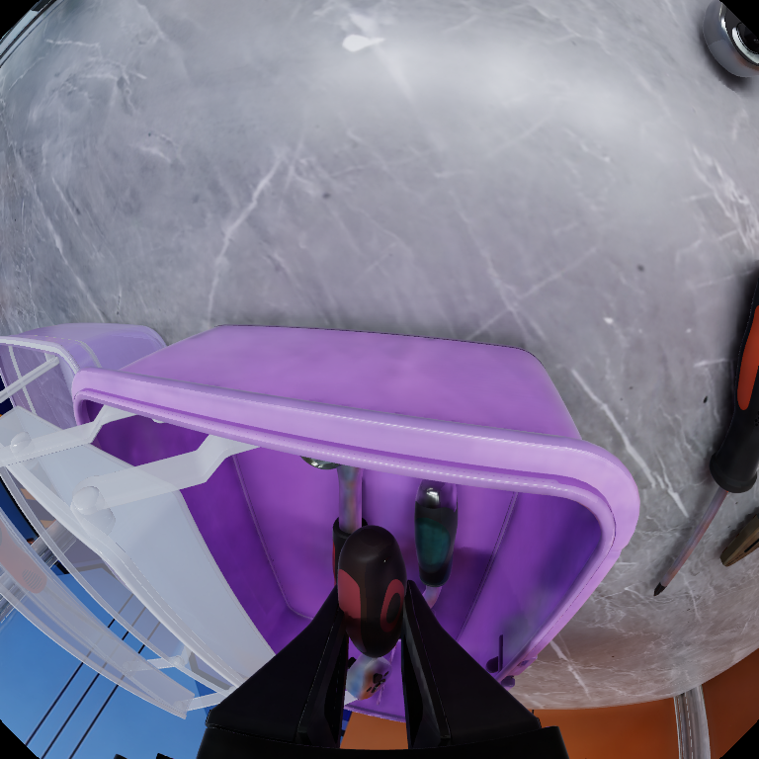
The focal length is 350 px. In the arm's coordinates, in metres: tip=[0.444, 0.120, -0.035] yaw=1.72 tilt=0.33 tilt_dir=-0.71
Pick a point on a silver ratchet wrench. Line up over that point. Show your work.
Silver ratchet wrench: pixel (433, 545)
Where the gripper would land: (399, 510)
Offset right in the picture ≈ 0.019 m
Offset up in the picture ≈ 0.009 m, ignoring height (the point only appears below the landing spot because of the viewpoint)
Picture right, in the arm's axes = (cos(yaw), sin(yaw)) = (cos(1.72), sin(1.72)) = (-0.149, 0.989)
Picture up, in the arm's axes = (-sin(yaw), cos(yaw)) = (-0.989, -0.149)
Move = offset right × picture right + offset up × picture up = 0.019 × (-0.149, 0.989) + 0.009 × (-0.989, -0.149) = (-0.012, 0.017) m
Target = tip + move = (0.444, 0.120) + (-0.012, 0.017) = (0.432, 0.137) m
Length of the move = √((-0.012)² + 0.017²) = 0.021 m
Lined up to begin with (within 0.02 m)? 0.021 ≥ 0.02, so no
